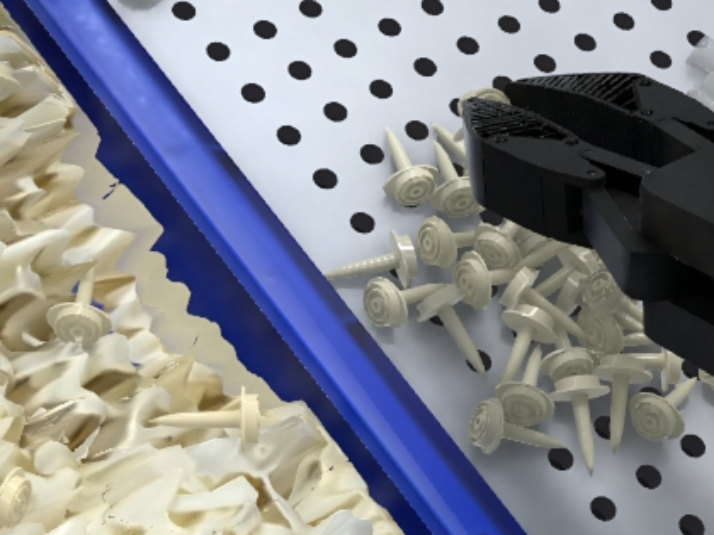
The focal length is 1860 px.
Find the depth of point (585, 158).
24.6 in.
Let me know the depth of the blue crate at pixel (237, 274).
25.8 in.
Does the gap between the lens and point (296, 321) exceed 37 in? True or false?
False.
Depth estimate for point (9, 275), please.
26.6 in.
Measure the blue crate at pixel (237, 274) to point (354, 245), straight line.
3.4 in.
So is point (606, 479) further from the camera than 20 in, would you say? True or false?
True.
